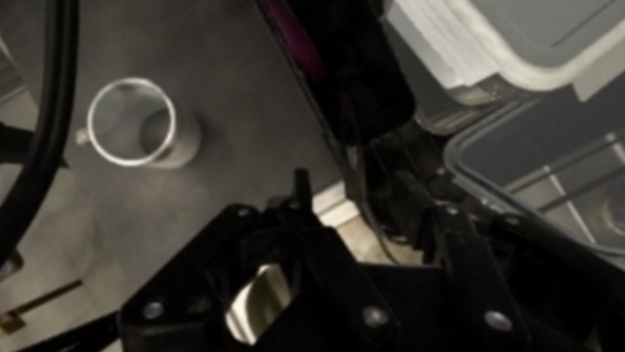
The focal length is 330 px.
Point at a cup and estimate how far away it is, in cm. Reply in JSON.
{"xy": [172, 138], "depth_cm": 27.1}
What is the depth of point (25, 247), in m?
1.22
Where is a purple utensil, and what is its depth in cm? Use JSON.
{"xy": [287, 21], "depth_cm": 18.2}
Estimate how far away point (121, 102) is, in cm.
29.9
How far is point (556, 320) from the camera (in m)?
0.10
